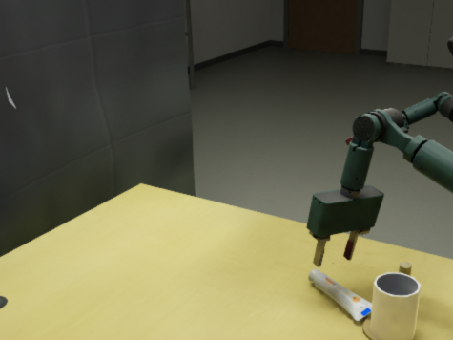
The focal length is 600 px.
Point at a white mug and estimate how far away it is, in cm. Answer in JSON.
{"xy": [397, 326], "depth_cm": 109.4}
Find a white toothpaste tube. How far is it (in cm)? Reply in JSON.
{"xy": [354, 302], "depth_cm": 119.6}
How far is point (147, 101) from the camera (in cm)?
222.8
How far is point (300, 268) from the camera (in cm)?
136.8
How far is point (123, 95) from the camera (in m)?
2.12
